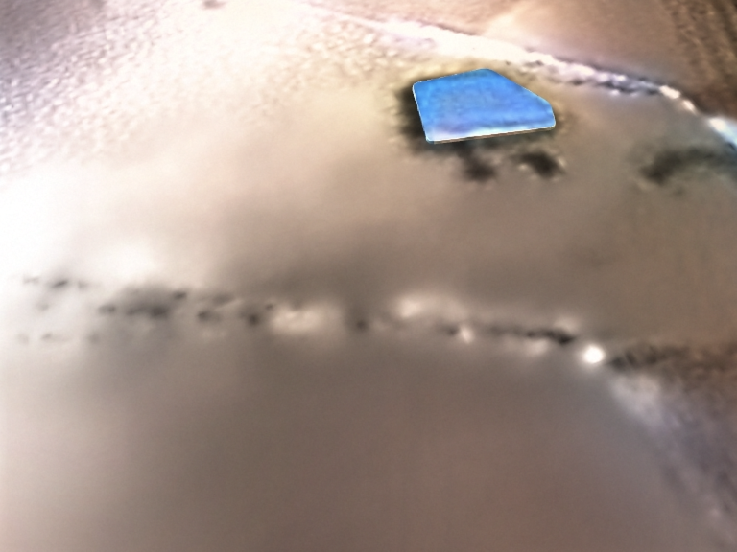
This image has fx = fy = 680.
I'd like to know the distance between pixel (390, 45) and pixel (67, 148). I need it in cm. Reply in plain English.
Going straight from pixel (390, 45) to pixel (67, 148) covers 11.6 centimetres.
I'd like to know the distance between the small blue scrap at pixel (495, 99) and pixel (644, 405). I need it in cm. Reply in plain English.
Going straight from the small blue scrap at pixel (495, 99) to pixel (644, 405) covers 10.6 centimetres.
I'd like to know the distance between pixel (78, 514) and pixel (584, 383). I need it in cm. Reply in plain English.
Going straight from pixel (78, 514) to pixel (584, 383) covers 13.1 centimetres.
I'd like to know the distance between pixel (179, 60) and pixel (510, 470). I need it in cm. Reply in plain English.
Going straight from pixel (179, 60) to pixel (510, 470) covers 18.0 centimetres.
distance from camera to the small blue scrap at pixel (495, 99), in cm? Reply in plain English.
The distance between the lens and the small blue scrap at pixel (495, 99) is 22.0 centimetres.
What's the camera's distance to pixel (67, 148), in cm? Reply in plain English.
The distance from the camera to pixel (67, 148) is 22.9 centimetres.
